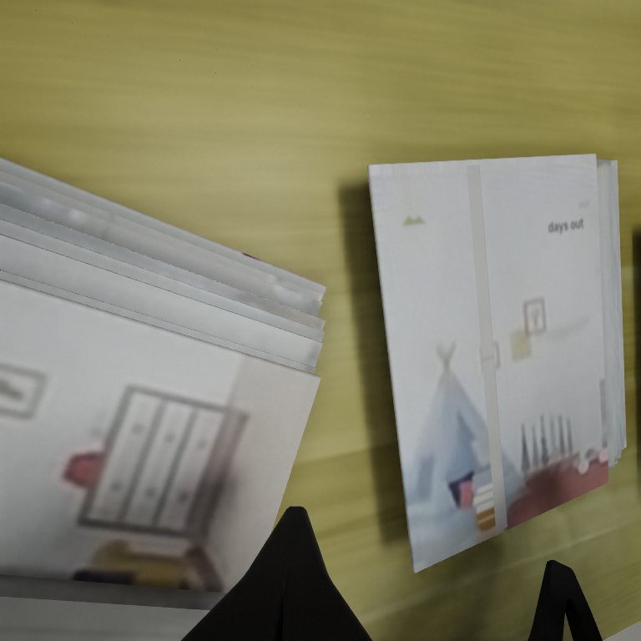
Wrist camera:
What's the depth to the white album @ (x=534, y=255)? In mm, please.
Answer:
201
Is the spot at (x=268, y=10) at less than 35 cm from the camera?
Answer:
yep
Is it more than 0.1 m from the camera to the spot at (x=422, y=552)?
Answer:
yep
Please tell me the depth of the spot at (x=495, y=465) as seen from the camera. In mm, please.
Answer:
203
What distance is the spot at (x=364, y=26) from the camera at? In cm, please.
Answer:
18.7
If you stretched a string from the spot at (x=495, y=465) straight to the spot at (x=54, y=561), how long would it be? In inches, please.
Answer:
7.1
